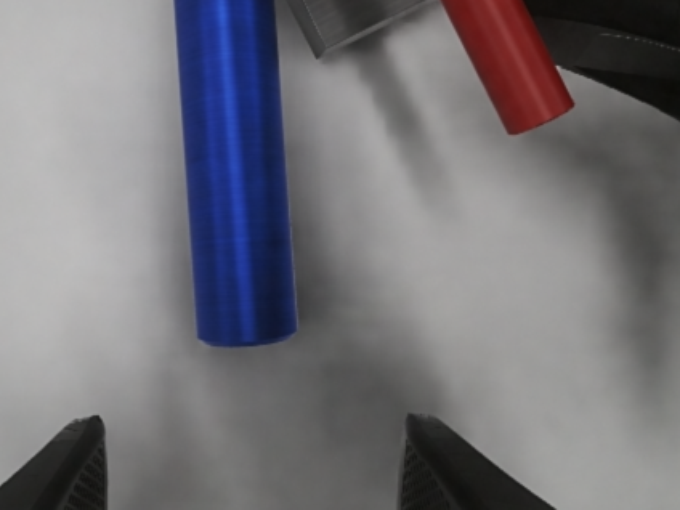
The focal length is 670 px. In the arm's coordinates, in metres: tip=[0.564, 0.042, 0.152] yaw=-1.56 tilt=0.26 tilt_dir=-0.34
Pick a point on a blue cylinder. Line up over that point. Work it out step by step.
Blue cylinder: pixel (247, 113)
Going straight down, the gripper lands at: (217, 363)
Offset right in the picture ≈ 0.006 m
Offset up in the picture ≈ 0.070 m
Picture right, in the arm's axes = (cos(yaw), sin(yaw)) = (cos(-1.56), sin(-1.56)) = (0.011, -1.000)
Picture up, in the arm's axes = (-sin(yaw), cos(yaw)) = (1.000, 0.011)
Move = offset right × picture right + offset up × picture up = 0.006 × (0.011, -1.000) + 0.070 × (1.000, 0.011) = (0.070, -0.005) m
Target = tip + move = (0.564, 0.042) + (0.070, -0.005) = (0.634, 0.037) m
Length of the move = √(0.070² + (-0.005)²) = 0.070 m
Already lined up (within 0.02 m)? 0.070 ≥ 0.02, so no
